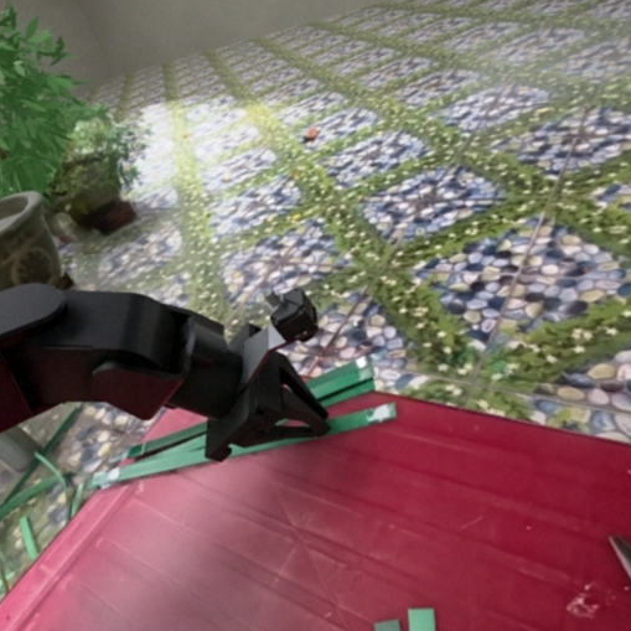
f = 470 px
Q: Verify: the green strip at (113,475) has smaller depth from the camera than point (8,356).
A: no
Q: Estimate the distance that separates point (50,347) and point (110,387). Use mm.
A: 44mm
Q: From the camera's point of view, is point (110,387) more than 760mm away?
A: no
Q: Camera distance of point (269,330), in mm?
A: 344mm
